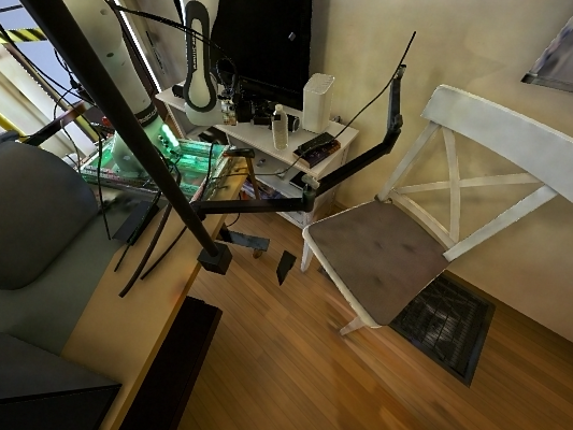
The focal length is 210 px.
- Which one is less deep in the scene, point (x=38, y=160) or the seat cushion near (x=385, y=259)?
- point (x=38, y=160)
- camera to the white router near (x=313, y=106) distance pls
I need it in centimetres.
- 92.1 cm
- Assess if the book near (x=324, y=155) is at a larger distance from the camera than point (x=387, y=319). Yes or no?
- yes
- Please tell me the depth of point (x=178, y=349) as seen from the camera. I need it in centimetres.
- 85.6 cm
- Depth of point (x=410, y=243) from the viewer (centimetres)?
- 84.7 cm
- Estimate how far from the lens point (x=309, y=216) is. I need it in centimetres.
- 117.6 cm
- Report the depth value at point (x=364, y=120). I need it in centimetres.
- 100.7 cm
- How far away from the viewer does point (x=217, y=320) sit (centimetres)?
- 97.6 cm
